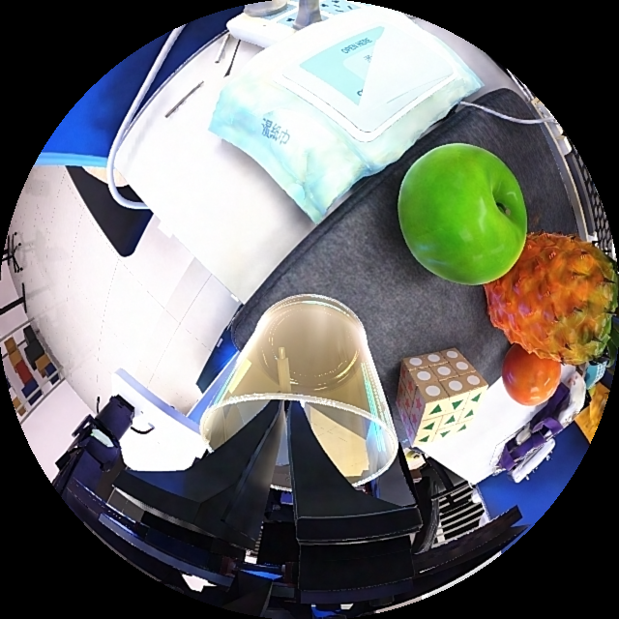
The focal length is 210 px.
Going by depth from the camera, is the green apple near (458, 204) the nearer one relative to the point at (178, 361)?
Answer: Yes.
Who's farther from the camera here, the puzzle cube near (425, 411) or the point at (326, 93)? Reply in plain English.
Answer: The puzzle cube near (425, 411) sits farther back.
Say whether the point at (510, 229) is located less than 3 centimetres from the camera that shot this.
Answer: No.
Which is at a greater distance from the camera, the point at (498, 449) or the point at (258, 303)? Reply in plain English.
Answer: The point at (498, 449) is the farther one.
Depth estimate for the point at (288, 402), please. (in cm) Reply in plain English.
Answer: It's about 9.8 centimetres away.
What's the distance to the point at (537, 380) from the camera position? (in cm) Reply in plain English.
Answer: Estimated at 11.1 centimetres.
